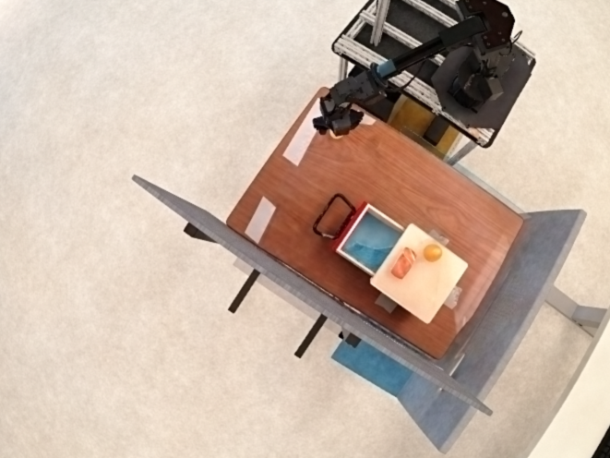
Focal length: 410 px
lens-to-white drawer box at (419, 288) distance: 30.0 in
lens-to-open drawer at (349, 228) distance: 31.2 in
lens-to-point at (407, 100) distance: 55.0 in
